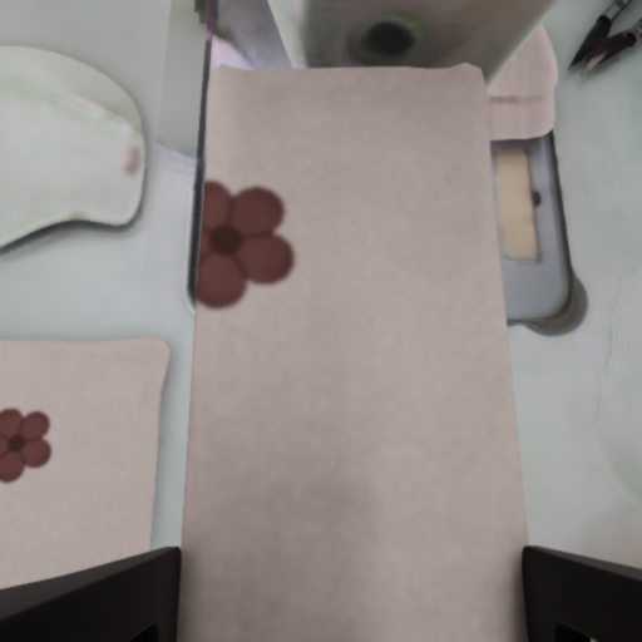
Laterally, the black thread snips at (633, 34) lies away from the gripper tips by 15.9 cm to the right.
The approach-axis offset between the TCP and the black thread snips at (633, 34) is 20.1 cm.
